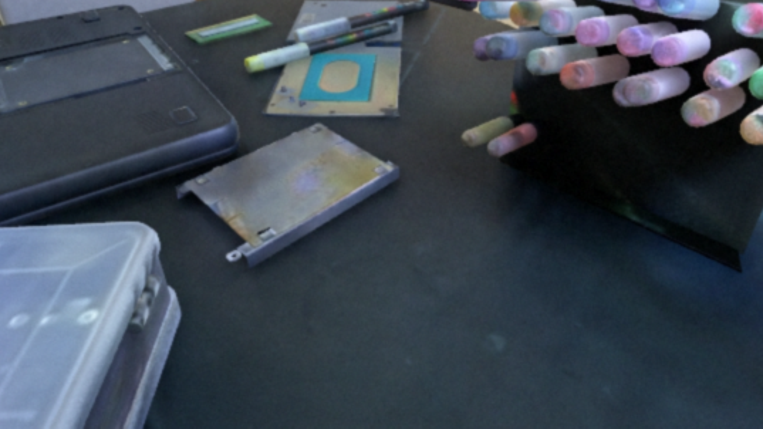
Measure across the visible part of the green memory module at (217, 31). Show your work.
True span: about 7.0 cm
Edges: (190, 39), (264, 19)
Span in the image = sqrt((264 - 190)^2 + (39 - 19)^2) = 77 px
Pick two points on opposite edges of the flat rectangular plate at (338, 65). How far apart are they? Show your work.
True span: about 9.0 cm
Edges: (284, 65), (399, 66)
Span in the image = sqrt((399 - 284)^2 + (66 - 65)^2) = 115 px
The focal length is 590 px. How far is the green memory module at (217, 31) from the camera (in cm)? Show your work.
Depth = focal length * true span / span in the image = 590 * 7.0 / 77 = 53.6 cm
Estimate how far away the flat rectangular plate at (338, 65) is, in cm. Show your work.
Depth = focal length * true span / span in the image = 590 * 9.0 / 115 = 46.2 cm
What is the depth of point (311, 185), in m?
0.325
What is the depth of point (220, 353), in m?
0.243
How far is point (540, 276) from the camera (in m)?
0.284
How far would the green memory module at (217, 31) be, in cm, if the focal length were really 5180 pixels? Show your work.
Depth = focal length * true span / span in the image = 5180 * 7.0 / 77 = 470.9 cm
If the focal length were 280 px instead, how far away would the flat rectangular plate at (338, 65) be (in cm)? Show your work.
Depth = focal length * true span / span in the image = 280 * 9.0 / 115 = 21.9 cm
